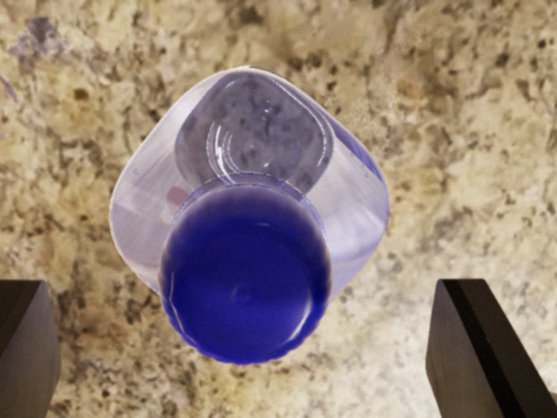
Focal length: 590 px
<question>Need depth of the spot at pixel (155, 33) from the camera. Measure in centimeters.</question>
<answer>26.0 cm.</answer>
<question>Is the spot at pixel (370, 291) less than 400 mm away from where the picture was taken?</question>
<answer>Yes.</answer>
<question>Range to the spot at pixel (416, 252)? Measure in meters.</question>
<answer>0.289 m.</answer>
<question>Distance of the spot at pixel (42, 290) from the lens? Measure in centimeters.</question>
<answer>9.7 cm.</answer>
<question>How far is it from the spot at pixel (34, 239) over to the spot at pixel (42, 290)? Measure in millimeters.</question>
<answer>200 mm.</answer>
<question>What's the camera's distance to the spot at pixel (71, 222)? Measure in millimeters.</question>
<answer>280 mm.</answer>
